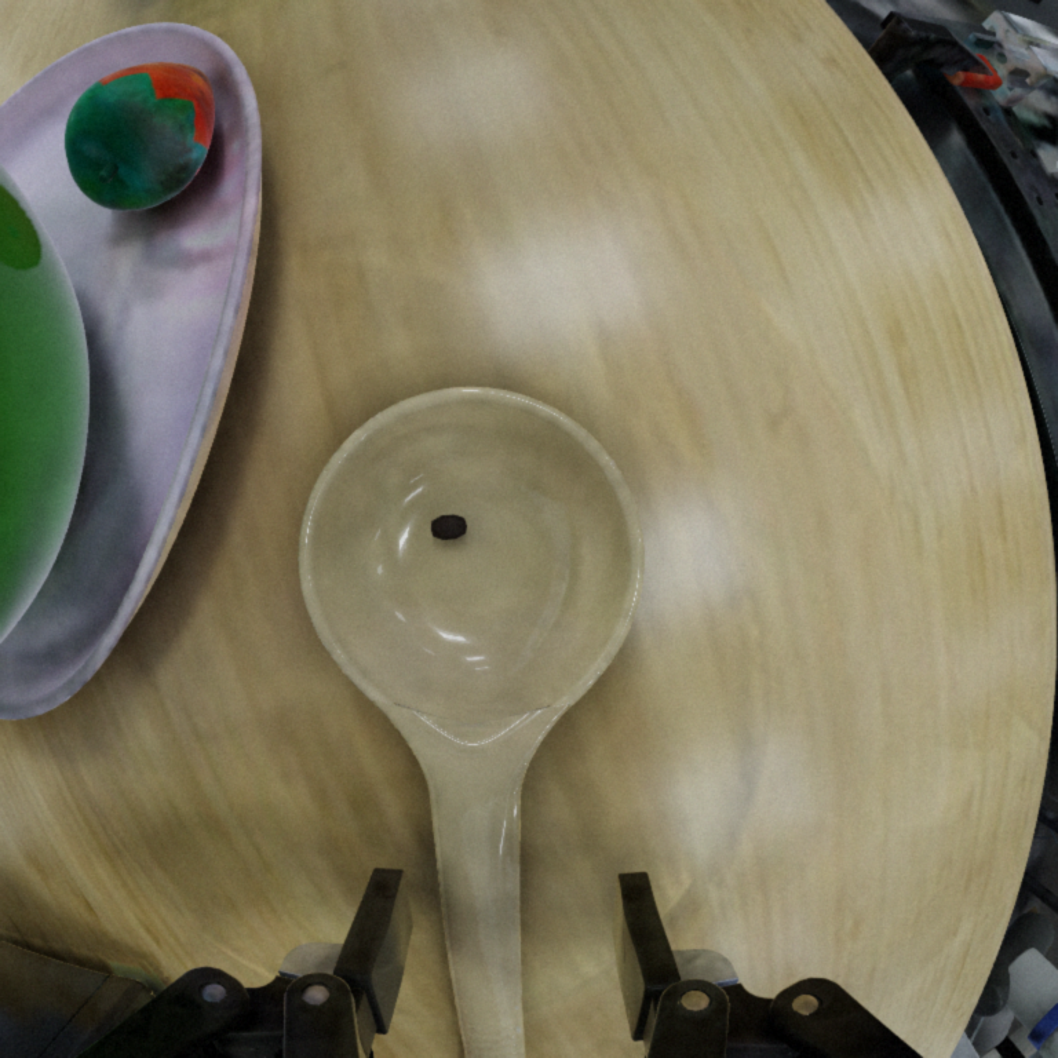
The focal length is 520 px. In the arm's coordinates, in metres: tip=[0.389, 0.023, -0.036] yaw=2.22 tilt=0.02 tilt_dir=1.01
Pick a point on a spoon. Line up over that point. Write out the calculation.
Spoon: at (547, 492)
Spot straight below the gripper: (512, 860)
Gap right in the image ~ 0.009 m
Gap up in the image ~ 0.096 m
Image right, in the arm's axes = (cos(yaw), sin(yaw)) = (cos(2.22), sin(2.22)) = (-0.605, 0.797)
Image up, in the arm's axes = (-sin(yaw), cos(yaw)) = (-0.797, -0.605)
Move = gap right * image right + gap up * image up = 0.009 * (-0.605, 0.797) + 0.096 * (-0.797, -0.605) = (-0.082, -0.051) m
Target = tip + move = (0.389, 0.023) + (-0.082, -0.051) = (0.307, -0.028) m
Distance to move = sqrt((-0.082)**2 + (-0.051)**2) = 0.097 m
Lined up to begin with (within 0.02 m)? 0.097 >= 0.02, so no
